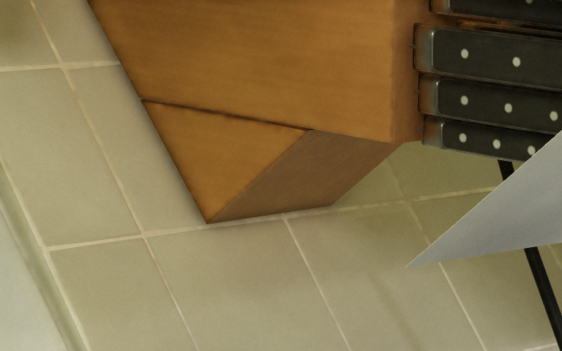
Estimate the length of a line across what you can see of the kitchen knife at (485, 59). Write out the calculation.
Real size ≈ 2.5 cm
Endpoints: (483, 80), (490, 31)
Size in pixels = √((490 − 483)² + (80 − 31)²) = 49 px
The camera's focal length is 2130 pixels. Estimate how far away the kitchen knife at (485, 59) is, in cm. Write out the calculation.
Depth = focal length × real size / size in pixels = 2130 × 2.5 / 49 = 108.7 cm
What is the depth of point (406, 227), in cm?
130.0
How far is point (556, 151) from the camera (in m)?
0.93
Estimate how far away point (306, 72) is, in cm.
112.0
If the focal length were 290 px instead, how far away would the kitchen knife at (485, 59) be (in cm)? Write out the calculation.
Depth = focal length × real size / size in pixels = 290 × 2.5 / 49 = 14.8 cm
